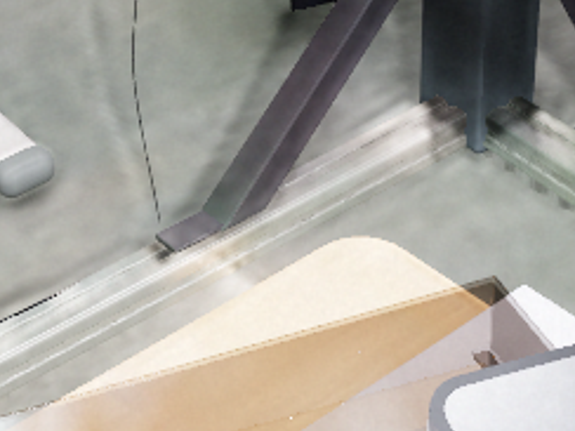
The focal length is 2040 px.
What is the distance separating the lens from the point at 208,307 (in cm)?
182.0

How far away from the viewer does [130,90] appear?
82.29 inches

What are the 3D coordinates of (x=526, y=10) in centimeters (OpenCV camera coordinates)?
(22.3, -19.2, 192.6)

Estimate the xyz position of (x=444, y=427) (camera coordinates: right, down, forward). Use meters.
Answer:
(0.038, 0.051, 0.498)

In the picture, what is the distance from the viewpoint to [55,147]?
2.014 meters

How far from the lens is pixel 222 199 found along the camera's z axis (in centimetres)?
183.9

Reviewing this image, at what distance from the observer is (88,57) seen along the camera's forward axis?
214.0cm

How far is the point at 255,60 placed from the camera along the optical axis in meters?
2.131

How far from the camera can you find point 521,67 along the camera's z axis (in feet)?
6.443

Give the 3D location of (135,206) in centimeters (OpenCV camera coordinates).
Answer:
(-14.4, -0.9, 193.7)

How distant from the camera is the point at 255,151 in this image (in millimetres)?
1834

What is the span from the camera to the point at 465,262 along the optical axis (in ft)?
6.118
